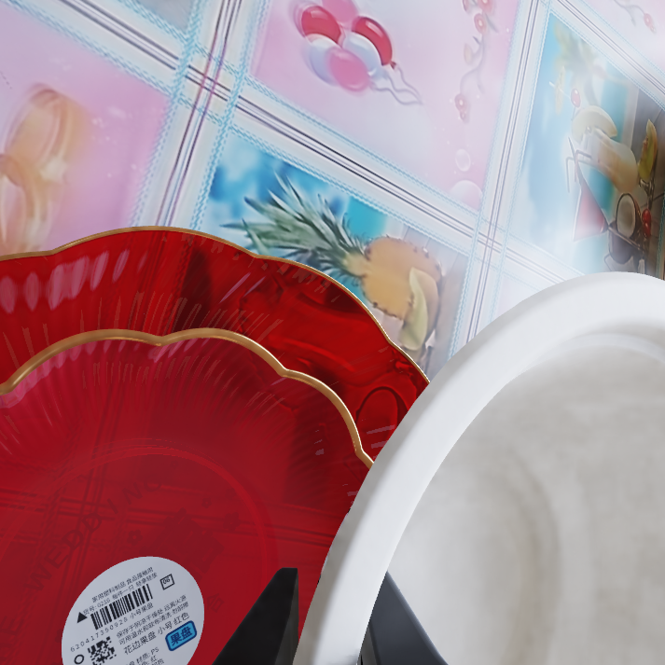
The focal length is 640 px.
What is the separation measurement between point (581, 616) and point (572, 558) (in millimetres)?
14

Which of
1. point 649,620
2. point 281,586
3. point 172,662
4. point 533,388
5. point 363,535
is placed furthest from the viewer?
point 172,662

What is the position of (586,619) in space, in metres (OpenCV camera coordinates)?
(0.062, 0.070, 0.155)

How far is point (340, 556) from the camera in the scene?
71mm

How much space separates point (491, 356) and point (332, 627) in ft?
0.13

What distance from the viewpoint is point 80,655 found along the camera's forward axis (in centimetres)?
18.9

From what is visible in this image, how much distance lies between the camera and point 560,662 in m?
0.15

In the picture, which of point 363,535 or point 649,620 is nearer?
point 363,535

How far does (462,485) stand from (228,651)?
7.7cm

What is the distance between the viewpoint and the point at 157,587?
203 mm

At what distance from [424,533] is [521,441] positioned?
32 millimetres

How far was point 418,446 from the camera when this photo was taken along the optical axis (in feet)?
0.25

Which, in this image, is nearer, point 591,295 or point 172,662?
point 591,295

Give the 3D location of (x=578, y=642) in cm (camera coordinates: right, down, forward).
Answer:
(6.0, 7.5, 15.4)

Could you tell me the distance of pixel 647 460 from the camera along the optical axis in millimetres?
144

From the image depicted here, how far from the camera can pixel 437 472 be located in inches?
5.41

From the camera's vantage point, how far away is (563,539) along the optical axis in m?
0.16

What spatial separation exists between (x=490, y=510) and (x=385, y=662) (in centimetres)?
8.3

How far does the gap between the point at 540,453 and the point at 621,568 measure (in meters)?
0.04

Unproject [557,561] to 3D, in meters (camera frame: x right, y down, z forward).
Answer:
(0.055, 0.057, 0.157)

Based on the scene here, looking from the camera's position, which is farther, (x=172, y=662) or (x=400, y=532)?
(x=172, y=662)

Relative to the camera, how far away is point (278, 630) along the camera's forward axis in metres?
0.08

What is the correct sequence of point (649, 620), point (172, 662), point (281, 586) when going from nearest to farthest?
point (281, 586), point (649, 620), point (172, 662)
